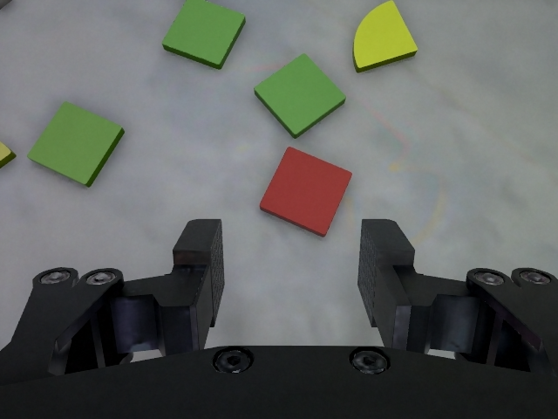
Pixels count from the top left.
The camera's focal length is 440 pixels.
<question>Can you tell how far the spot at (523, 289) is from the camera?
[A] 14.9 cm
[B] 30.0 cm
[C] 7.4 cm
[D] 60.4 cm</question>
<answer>C</answer>
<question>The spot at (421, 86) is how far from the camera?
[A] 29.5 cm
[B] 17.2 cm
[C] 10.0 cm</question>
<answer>B</answer>
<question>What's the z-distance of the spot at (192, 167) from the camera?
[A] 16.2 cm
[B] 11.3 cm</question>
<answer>A</answer>
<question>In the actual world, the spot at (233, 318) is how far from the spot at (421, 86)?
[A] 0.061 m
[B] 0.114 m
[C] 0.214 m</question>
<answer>B</answer>
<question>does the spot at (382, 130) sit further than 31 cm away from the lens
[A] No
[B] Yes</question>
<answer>A</answer>
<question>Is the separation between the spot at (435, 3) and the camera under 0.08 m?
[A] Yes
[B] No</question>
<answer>B</answer>
